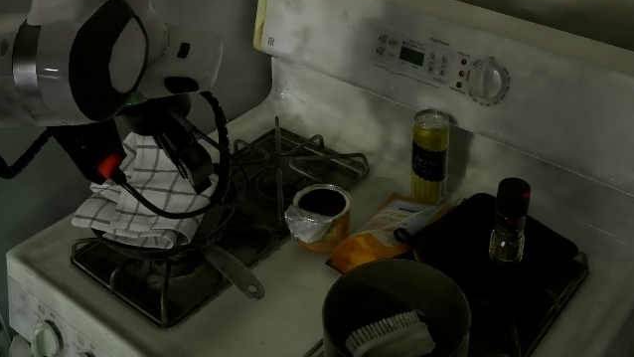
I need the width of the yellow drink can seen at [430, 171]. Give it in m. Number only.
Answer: 0.056
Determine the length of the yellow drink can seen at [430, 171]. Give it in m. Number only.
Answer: 0.145
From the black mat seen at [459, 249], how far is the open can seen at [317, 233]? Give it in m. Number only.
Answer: 0.200
